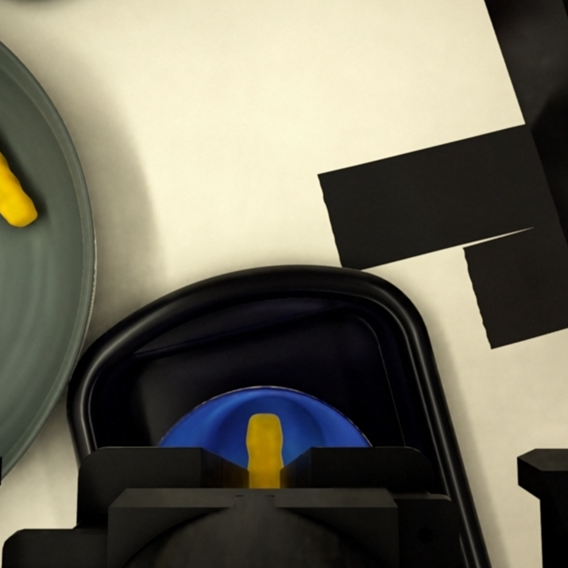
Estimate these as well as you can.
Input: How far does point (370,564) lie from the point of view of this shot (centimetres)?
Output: Its depth is about 8.0 centimetres.
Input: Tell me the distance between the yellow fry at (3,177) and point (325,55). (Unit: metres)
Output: Just about 0.162 metres.
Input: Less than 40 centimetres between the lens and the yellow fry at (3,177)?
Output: yes
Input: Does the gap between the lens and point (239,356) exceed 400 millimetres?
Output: no
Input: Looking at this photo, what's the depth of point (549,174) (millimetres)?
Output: Somewhere near 1011 millimetres.
